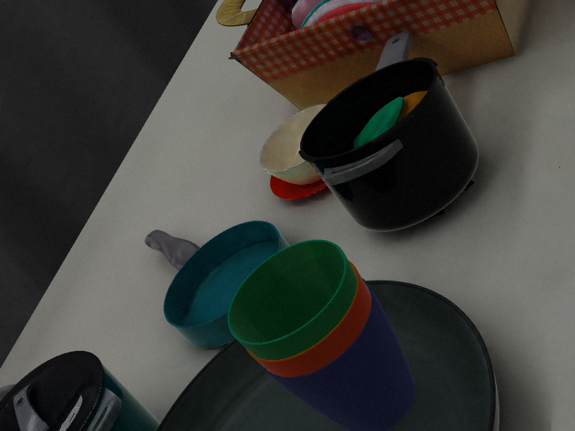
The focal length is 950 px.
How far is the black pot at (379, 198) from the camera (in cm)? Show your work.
Actual size ≈ 10.8 cm
Edge pixels: (334, 194), (452, 96)
Apparent size = √((452 − 334)² + (194 − 96)²) = 153 px
Depth = focal length × actual size ÷ apparent size = 950 × 10.8 ÷ 153 = 67.1 cm
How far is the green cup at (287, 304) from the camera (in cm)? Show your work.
Actual size ≈ 7.8 cm
Edge pixels: (245, 347), (342, 250)
Apparent size = √((342 − 245)² + (347 − 250)²) = 137 px
Depth = focal length × actual size ÷ apparent size = 950 × 7.8 ÷ 137 = 54.1 cm
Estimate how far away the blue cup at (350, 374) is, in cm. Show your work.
Actual size ≈ 6.3 cm
Edge pixels: (312, 407), (396, 336)
Apparent size = √((396 − 312)² + (407 − 336)²) = 110 px
Depth = focal length × actual size ÷ apparent size = 950 × 6.3 ÷ 110 = 54.4 cm
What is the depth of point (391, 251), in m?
0.70
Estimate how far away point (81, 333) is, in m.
0.87
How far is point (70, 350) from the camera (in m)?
0.86
